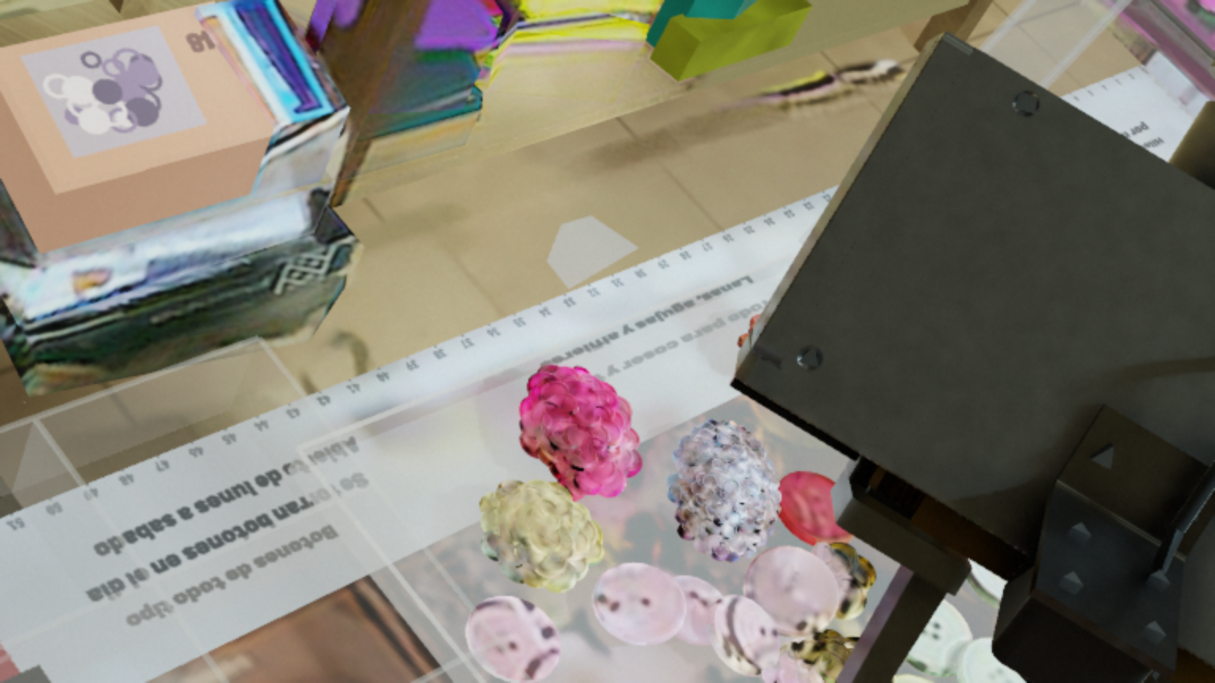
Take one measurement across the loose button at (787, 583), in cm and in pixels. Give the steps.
Actual size ≈ 2.5 cm
Edge pixels: (761, 553), (825, 626)
Apparent size = √((825 - 761)² + (626 - 553)²) = 97 px
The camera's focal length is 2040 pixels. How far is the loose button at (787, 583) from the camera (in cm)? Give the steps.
Distance from the camera = focal length × actual size / apparent size = 2040 × 2.5 / 97 = 52.6 cm
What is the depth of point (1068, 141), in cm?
36.4
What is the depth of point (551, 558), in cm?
50.3
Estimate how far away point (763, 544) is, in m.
0.541
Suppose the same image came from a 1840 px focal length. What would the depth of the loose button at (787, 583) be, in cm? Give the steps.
Distance from the camera = focal length × actual size / apparent size = 1840 × 2.5 / 97 = 47.4 cm
